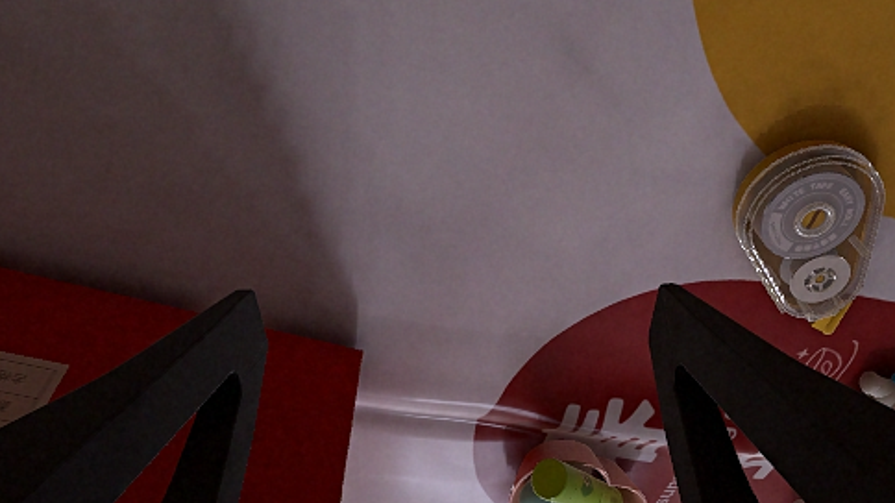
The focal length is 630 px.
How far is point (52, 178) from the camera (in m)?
0.216
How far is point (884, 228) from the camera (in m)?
0.245
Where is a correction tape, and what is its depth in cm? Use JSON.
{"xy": [799, 246], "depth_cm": 23.0}
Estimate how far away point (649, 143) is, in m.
0.220
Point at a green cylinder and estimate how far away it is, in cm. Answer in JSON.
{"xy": [555, 476], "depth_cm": 27.3}
